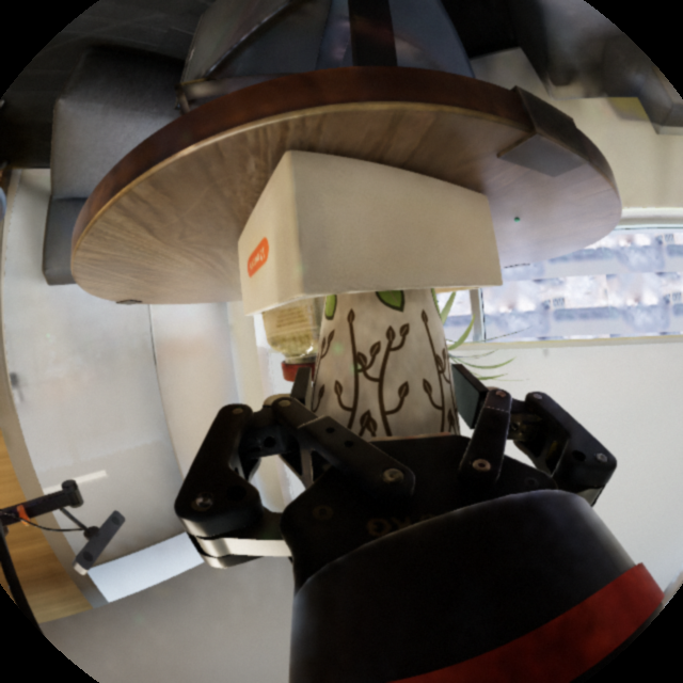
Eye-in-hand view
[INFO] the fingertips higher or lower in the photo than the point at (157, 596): higher
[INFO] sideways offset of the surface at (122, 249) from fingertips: 18 centimetres left
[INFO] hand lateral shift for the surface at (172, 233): 13 centimetres left
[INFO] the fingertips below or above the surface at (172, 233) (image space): below
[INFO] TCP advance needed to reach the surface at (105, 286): 11 centimetres
